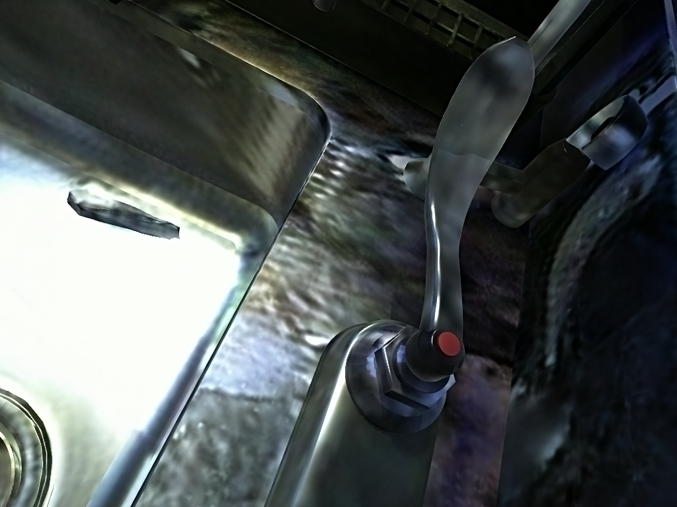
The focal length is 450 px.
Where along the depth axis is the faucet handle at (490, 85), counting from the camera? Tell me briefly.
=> Maybe 0.163 m.
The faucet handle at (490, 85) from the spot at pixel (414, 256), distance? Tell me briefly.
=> Straight line: 0.100 m.
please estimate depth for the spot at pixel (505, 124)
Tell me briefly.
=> Its depth is about 0.172 m.
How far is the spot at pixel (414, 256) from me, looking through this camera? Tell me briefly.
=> Somewhere near 0.240 m.
